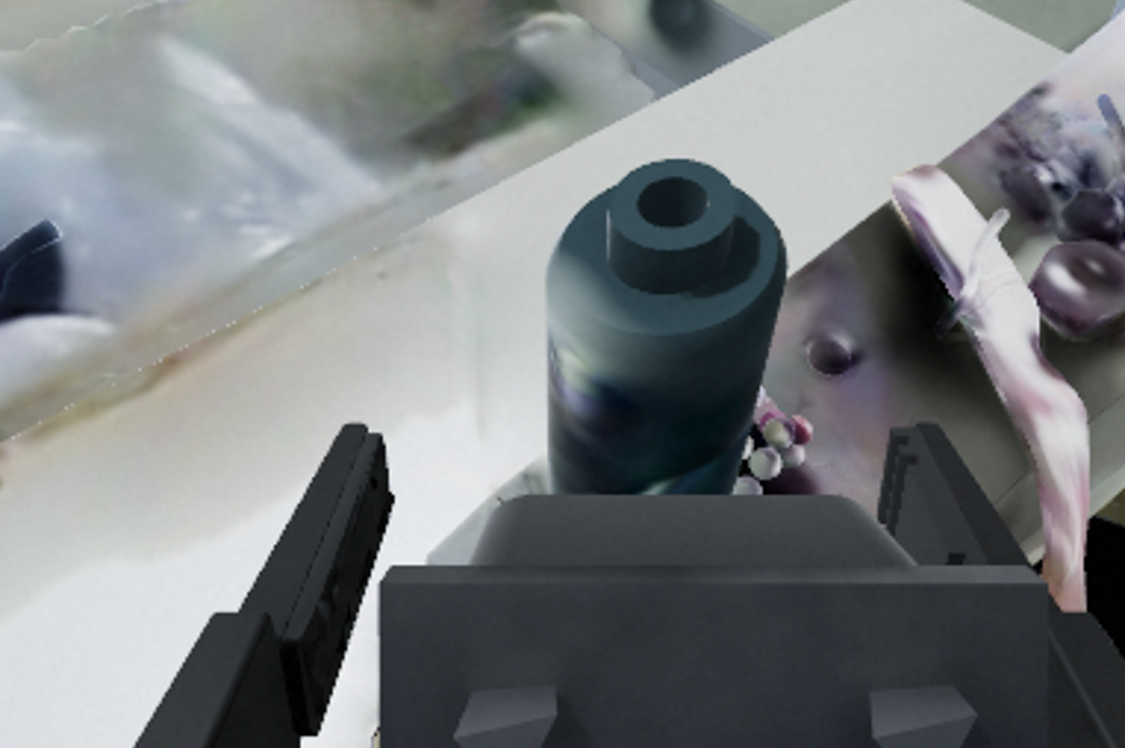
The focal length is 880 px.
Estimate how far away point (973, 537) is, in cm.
10.5
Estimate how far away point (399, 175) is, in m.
0.72
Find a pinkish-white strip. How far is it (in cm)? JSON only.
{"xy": [1067, 443], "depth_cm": 20.3}
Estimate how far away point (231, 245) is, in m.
0.66
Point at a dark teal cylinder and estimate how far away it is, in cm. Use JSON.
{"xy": [675, 399], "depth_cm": 13.0}
